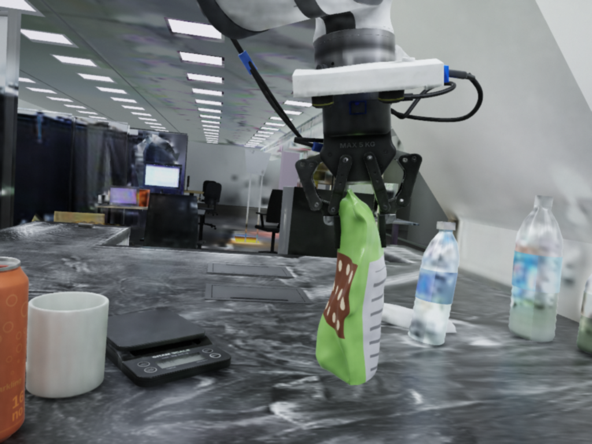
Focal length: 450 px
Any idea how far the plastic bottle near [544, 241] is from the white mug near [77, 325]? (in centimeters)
77.0
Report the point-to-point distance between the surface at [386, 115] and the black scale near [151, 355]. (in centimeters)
41.2
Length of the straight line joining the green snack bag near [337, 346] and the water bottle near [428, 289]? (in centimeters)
34.5
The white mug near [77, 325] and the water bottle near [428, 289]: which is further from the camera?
water bottle
